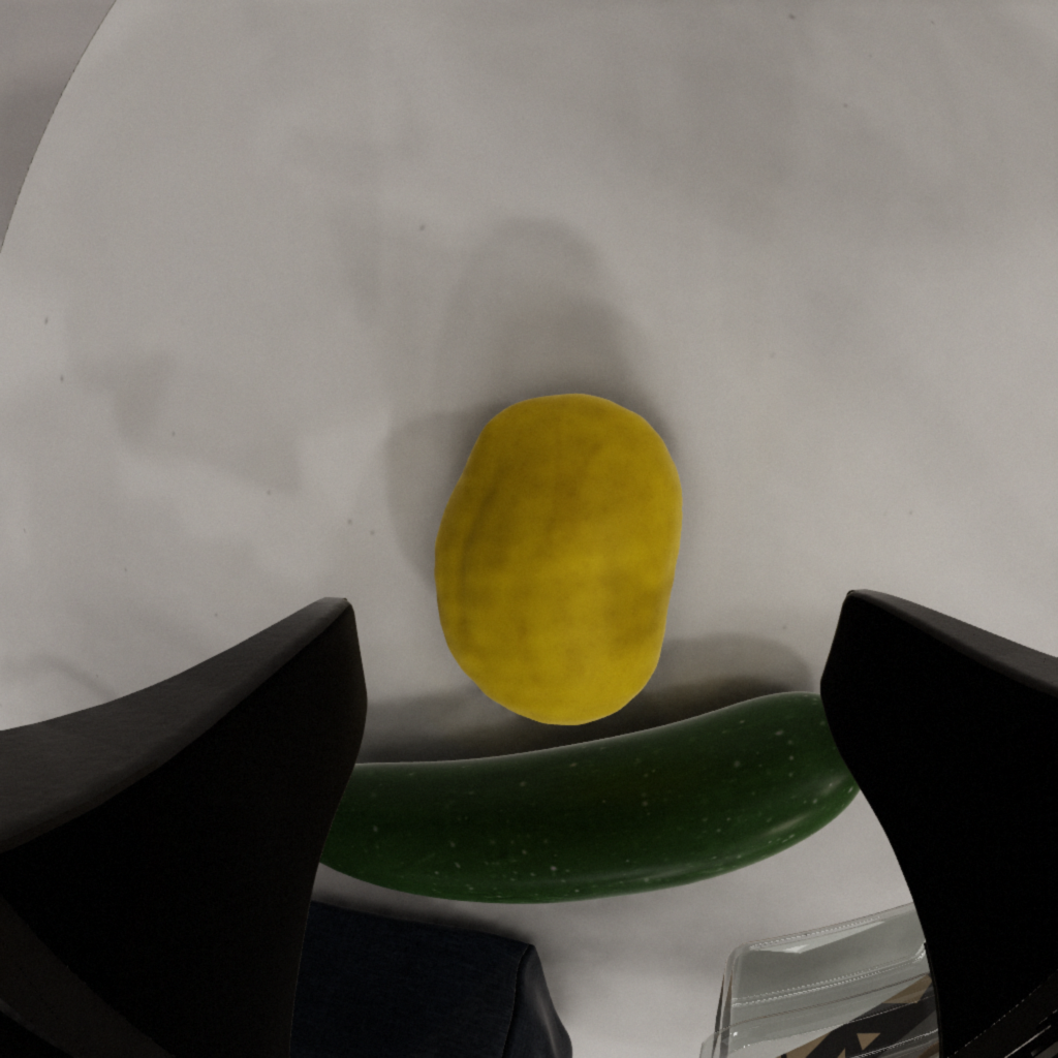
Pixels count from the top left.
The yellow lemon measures 4.3 cm across.
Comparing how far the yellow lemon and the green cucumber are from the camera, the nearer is the yellow lemon.
